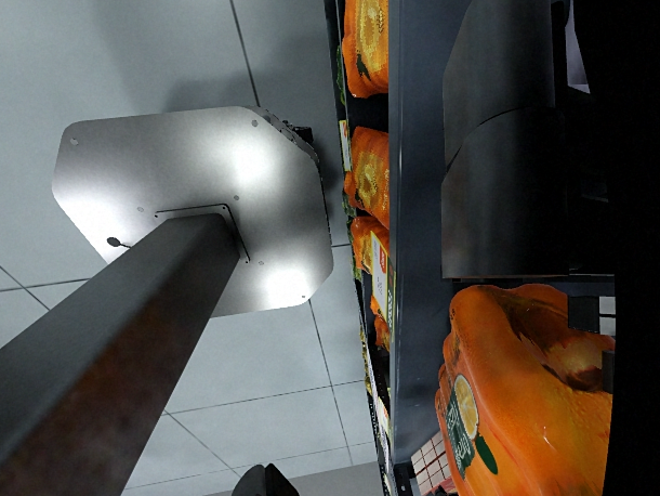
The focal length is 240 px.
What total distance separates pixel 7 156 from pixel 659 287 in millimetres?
1497

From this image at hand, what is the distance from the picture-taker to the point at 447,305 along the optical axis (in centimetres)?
26.4

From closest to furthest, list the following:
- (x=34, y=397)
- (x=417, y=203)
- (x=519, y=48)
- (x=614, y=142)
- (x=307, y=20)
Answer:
1. (x=614, y=142)
2. (x=519, y=48)
3. (x=417, y=203)
4. (x=34, y=397)
5. (x=307, y=20)

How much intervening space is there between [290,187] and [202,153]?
195mm

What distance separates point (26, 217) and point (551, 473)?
1619 mm

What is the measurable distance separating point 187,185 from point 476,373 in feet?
2.256

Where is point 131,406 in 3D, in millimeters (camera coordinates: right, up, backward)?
(-237, -199, -309)

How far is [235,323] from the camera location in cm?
141.6

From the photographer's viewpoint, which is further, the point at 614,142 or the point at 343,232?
the point at 343,232

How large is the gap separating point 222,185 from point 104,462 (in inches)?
20.72

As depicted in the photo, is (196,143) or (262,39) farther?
(262,39)

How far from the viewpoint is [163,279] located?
16.47 inches

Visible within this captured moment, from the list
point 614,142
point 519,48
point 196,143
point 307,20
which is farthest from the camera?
point 307,20

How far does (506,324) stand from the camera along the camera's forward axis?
0.163m

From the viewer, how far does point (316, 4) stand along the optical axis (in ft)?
2.661

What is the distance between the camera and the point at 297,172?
62.6cm

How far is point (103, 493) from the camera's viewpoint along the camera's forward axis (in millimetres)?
256

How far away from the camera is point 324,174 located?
1.037 metres

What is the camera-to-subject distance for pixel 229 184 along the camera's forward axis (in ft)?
2.098

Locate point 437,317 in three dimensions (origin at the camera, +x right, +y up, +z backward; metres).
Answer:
(0.135, -0.089, -0.273)

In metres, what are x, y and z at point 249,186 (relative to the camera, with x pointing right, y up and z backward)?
(-0.184, 0.136, -0.642)

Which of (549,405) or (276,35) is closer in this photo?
(549,405)

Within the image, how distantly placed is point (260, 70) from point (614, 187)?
1054 millimetres
